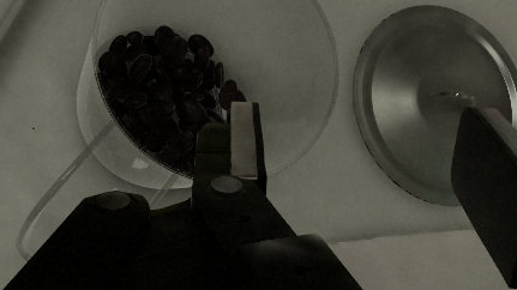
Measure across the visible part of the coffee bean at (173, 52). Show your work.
Physical size ≈ 1.3 cm
Edges: (167, 64), (181, 37)
Apparent size = √((181 − 167)² + (64 − 37)²) = 30 px
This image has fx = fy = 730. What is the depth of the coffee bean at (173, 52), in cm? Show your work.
Distance = focal length × physical size / apparent size = 730 × 1.3 / 30 = 31.6 cm
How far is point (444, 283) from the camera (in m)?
0.328
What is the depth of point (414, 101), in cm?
34.1
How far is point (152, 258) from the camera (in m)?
0.115
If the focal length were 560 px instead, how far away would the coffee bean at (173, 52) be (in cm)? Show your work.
Distance = focal length × physical size / apparent size = 560 × 1.3 / 30 = 24.3 cm
